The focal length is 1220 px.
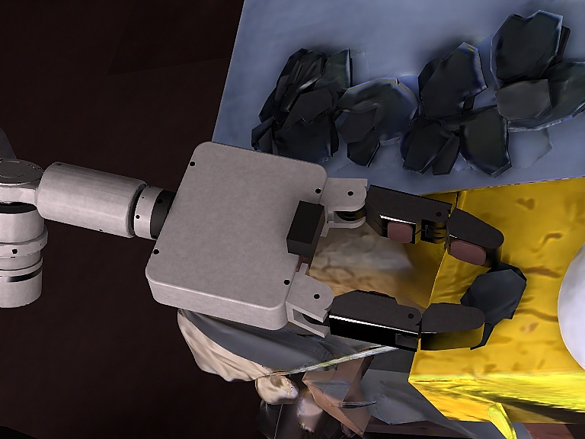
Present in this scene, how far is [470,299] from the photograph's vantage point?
1067 millimetres

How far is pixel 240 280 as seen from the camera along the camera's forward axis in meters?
1.041

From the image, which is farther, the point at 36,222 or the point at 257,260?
the point at 36,222

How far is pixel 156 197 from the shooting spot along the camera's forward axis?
3.568ft

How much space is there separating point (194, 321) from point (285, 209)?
0.278 meters

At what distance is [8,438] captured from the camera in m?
2.051

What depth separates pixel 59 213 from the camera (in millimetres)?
1104

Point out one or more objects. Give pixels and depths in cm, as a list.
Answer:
- dark flat slab (420,148): 118.4 cm

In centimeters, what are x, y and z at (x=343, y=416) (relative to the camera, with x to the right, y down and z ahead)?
(5.6, 21.5, 133.5)

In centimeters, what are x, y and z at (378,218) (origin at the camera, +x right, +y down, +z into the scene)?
(7.6, -0.1, 107.7)

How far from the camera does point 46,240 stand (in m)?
1.157

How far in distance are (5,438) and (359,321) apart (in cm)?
120.3

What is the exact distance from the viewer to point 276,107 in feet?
4.272

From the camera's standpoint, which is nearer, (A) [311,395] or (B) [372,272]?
(B) [372,272]

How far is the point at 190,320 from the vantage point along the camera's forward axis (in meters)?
1.320

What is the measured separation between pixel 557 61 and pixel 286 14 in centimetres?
34.7

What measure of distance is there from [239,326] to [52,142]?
1692 mm

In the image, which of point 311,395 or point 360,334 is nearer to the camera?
point 360,334
